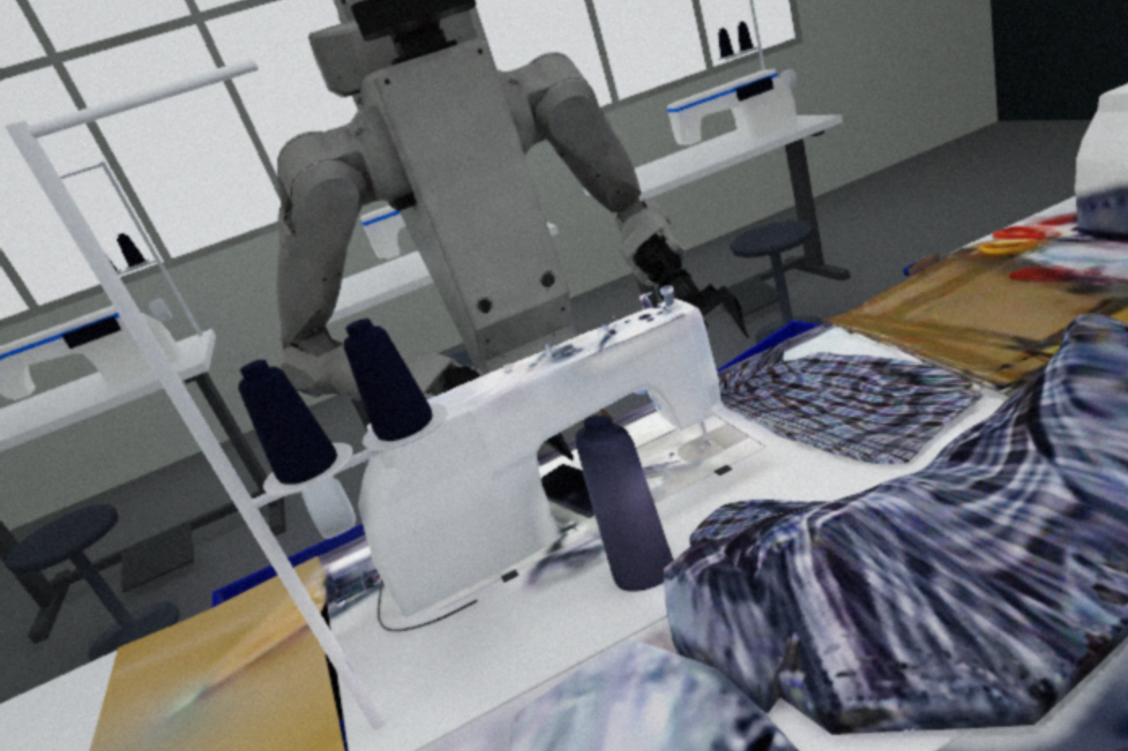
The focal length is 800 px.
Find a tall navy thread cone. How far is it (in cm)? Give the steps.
Pixel: (630, 562)
Edges: (592, 417), (649, 588)
Apparent size = √((649 − 592)² + (588 − 417)²) = 180 px
Real size ≈ 23.7 cm
Depth = focal length × real size ÷ apparent size = 800 × 23.7 ÷ 180 = 105.3 cm
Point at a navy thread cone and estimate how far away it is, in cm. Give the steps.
Pixel: (266, 385)
Edges: (241, 367), (314, 476)
Apparent size = √((314 − 241)² + (476 − 367)²) = 131 px
Real size ≈ 12.4 cm
Depth = focal length × real size ÷ apparent size = 800 × 12.4 ÷ 131 = 75.7 cm
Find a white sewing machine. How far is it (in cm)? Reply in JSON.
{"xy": [417, 518], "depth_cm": 109.2}
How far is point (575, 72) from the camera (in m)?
1.391
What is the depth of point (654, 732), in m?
0.790
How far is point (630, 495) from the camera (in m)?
0.992
